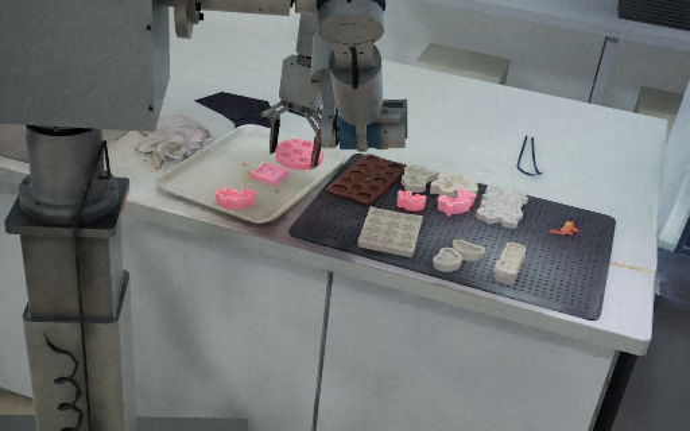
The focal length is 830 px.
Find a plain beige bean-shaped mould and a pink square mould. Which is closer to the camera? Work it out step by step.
Plain beige bean-shaped mould: at (464, 247), depth ≈ 159.6 cm
Pink square mould: at (275, 174), depth ≈ 176.9 cm
Compare the depths: 159.6 < 176.9
Closer to the camera: plain beige bean-shaped mould
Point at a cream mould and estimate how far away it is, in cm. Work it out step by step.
Pixel: (445, 187)
Edge pixels: (431, 184), (478, 184)
Size in pixels = 478 - 431 = 47 px
Real size ≈ 10.6 cm
Depth = focal length · real size / size in pixels = 830 · 10.6 / 47 = 187.2 cm
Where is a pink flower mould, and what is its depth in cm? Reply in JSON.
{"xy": [297, 158], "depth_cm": 169.6}
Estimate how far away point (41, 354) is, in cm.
125.6
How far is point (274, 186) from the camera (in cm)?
174.4
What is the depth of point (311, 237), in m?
1.588
